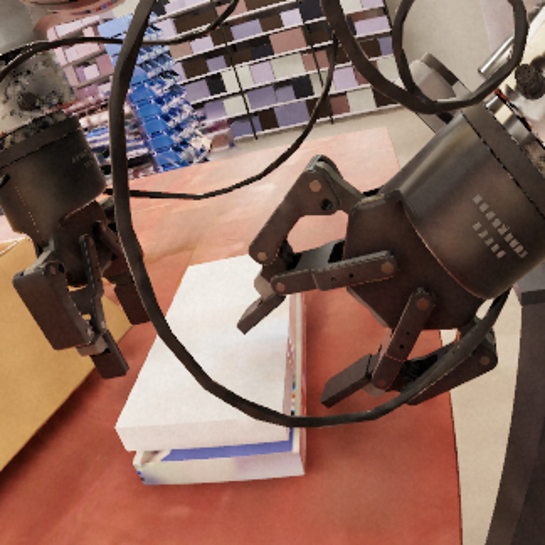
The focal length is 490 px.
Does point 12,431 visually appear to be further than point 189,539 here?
Yes

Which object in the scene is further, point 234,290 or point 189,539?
point 234,290

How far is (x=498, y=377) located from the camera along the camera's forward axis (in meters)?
1.621

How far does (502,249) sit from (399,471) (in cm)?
13.1

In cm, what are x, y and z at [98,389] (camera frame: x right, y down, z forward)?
(-13.9, 9.6, 37.6)

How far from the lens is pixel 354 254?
9.28 inches

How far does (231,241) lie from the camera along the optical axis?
0.601 meters

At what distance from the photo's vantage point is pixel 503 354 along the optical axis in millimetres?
1716

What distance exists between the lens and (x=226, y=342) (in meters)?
0.322

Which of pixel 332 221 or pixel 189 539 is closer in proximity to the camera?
pixel 189 539

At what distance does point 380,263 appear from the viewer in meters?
0.226

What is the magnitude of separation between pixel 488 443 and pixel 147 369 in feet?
4.592

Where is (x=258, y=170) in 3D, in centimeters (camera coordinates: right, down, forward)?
(-2.3, -18.2, 88.0)

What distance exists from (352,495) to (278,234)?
0.458 ft

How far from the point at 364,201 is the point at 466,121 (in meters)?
0.061

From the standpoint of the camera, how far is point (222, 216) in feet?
2.286

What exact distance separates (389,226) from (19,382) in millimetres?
282

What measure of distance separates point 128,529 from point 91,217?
0.214 m

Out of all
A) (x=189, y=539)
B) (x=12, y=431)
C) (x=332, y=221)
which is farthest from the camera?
(x=332, y=221)

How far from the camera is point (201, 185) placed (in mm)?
887

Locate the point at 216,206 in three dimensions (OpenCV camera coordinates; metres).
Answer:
(-0.085, -0.102, 0.749)

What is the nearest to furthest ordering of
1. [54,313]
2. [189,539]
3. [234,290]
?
[189,539] → [54,313] → [234,290]

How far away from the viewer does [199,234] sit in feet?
2.137
